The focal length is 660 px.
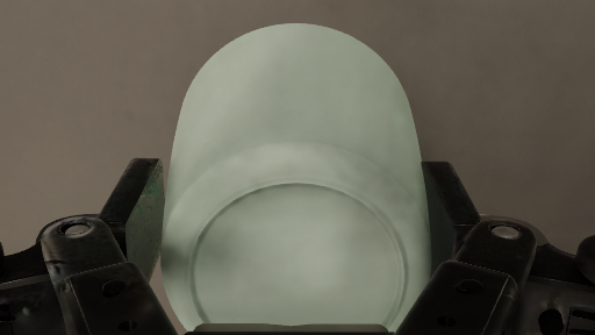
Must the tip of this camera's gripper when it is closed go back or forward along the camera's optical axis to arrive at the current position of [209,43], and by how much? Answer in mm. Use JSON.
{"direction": "forward", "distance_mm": 127}

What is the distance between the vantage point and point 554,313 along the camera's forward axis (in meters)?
0.119

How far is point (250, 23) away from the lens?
0.299 m

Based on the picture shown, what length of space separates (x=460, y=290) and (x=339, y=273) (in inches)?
1.56

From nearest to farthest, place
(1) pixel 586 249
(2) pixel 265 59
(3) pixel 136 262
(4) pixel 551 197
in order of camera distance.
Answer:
(1) pixel 586 249 → (3) pixel 136 262 → (2) pixel 265 59 → (4) pixel 551 197

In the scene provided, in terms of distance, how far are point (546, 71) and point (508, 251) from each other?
216mm

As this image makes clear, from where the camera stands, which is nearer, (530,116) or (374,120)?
(374,120)

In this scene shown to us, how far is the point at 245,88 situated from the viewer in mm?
155

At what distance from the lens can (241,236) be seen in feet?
0.431

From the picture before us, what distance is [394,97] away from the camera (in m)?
0.176

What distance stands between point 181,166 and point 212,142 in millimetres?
11

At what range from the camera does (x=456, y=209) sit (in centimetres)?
13.7

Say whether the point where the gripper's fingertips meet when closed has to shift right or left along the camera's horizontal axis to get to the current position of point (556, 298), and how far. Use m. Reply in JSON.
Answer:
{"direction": "right", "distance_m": 0.047}

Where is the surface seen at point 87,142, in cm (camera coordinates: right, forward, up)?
(-10.1, 31.8, 1.2)

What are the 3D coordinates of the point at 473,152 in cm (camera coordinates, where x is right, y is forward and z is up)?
(8.6, 32.1, 0.7)

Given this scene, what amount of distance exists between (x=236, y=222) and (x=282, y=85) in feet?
0.124

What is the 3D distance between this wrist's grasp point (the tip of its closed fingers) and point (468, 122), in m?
0.166

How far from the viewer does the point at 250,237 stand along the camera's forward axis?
13.2 cm

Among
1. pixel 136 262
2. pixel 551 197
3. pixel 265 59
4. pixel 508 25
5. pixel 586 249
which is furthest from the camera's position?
pixel 551 197

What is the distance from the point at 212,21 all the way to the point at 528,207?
0.180 meters

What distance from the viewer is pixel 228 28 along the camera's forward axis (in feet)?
0.983

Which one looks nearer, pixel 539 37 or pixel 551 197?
pixel 539 37

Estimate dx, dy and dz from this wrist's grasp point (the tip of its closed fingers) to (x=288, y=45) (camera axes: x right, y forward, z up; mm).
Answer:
(-2, 2, 39)

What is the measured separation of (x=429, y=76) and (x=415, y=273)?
0.188m

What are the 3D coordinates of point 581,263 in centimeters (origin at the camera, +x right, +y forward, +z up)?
(5.0, 11.7, -1.7)

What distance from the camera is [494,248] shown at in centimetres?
11.6

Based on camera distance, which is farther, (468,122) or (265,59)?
(468,122)
